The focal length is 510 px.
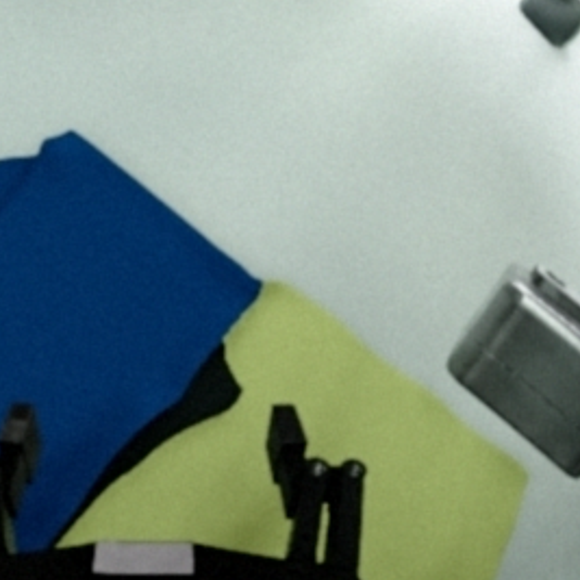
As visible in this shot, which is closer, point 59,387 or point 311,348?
point 59,387

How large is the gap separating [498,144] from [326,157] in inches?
9.10

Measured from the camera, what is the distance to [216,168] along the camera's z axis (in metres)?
0.322

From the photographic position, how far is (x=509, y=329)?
94 millimetres

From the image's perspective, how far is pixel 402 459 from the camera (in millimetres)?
294

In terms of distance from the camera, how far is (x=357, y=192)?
0.367 metres

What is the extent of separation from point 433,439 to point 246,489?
0.422 ft

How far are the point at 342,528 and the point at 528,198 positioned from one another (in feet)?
1.470

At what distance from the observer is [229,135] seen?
339mm

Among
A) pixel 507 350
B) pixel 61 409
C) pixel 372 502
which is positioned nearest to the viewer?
pixel 507 350

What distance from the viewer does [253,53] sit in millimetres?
388

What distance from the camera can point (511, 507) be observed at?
12.42 inches

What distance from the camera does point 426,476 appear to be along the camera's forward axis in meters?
0.296

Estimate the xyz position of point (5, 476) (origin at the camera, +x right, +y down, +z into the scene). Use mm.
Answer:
(-71, 50, 110)

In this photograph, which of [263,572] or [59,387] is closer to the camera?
[263,572]

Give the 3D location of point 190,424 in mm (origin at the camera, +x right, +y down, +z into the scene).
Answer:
(-48, 68, 245)

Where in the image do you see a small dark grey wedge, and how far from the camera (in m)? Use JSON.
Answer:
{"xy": [548, 11], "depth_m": 0.690}

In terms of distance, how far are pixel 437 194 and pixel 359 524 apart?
33.8 centimetres
